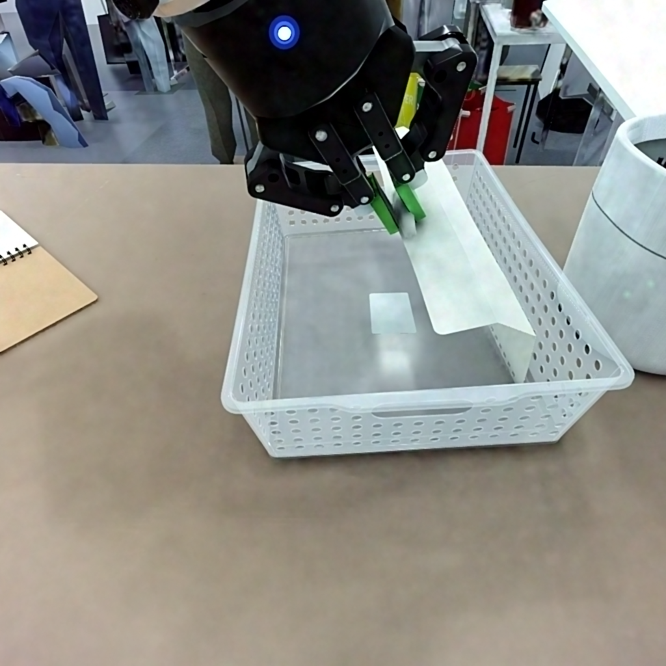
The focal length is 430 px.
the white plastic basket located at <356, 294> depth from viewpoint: 0.393m.
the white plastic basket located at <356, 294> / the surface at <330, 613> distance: 0.248m.
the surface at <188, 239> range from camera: 0.479m.
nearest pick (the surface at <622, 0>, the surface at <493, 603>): The surface at <493, 603>.
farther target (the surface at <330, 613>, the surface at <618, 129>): The surface at <618, 129>.
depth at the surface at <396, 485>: 0.267m.
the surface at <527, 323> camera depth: 0.255m.
